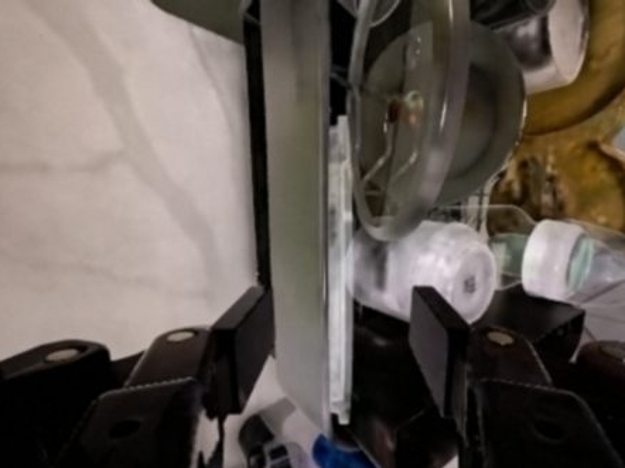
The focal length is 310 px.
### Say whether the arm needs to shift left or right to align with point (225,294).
Left, I think.

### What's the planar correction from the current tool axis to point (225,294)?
Shift 98 millimeters left and 44 millimeters down.

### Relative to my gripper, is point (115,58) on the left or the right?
Left for point (115,58).

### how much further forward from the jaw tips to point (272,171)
That'd be 99 millimeters.

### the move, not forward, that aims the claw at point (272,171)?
About 44 millimeters left and 53 millimeters up.

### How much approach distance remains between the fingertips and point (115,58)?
Approximately 117 millimeters.

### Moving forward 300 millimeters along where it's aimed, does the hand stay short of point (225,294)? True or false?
false

